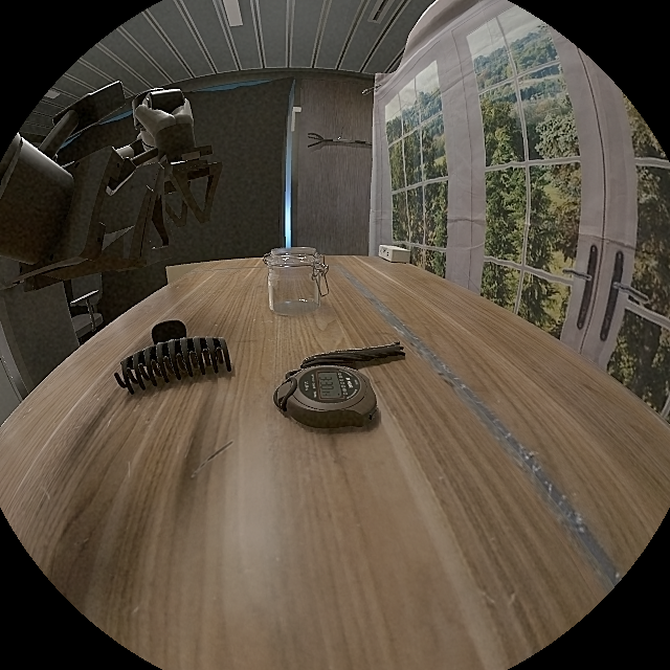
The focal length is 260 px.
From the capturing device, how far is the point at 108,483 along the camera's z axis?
0.326ft

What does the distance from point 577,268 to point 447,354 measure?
0.270m

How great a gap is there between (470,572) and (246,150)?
7.553 ft

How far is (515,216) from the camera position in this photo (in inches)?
14.69

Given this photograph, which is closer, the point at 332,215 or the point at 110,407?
the point at 110,407

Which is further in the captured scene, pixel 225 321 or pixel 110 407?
pixel 225 321

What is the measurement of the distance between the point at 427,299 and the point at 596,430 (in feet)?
1.180

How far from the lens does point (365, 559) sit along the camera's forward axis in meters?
0.087

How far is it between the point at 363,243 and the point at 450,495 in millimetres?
2199

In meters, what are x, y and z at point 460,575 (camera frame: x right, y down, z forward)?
(0.058, 0.111, 0.073)

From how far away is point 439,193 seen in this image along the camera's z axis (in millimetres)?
607

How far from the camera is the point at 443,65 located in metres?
0.382

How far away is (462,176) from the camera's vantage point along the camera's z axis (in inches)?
19.29

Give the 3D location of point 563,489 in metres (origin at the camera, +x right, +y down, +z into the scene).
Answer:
(0.149, 0.100, 0.100)

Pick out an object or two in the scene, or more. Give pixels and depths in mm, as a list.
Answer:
- handheld digital stopwatch (330, 392): 178 mm
- white box (398, 257): 837 mm
- clear jar (296, 280): 338 mm

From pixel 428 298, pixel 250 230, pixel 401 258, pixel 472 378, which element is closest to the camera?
pixel 472 378

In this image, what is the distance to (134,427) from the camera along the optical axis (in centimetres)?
14.8

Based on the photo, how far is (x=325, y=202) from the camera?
192.5 centimetres
